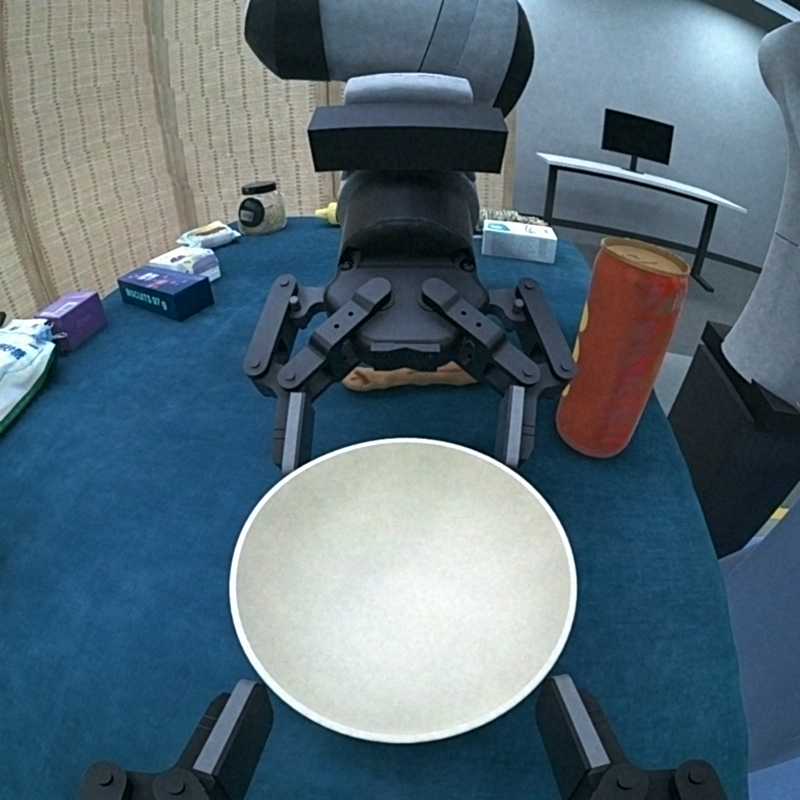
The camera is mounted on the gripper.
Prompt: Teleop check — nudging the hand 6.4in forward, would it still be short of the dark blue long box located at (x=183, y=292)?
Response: yes

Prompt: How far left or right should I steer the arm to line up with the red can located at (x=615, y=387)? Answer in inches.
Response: 5.0 right

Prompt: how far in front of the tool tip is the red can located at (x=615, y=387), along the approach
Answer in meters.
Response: 0.131

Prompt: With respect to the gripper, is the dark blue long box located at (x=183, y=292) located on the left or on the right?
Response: left

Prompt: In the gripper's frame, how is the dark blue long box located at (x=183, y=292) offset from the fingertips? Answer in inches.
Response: 9.5 left; 6.1 up; 13.1 forward

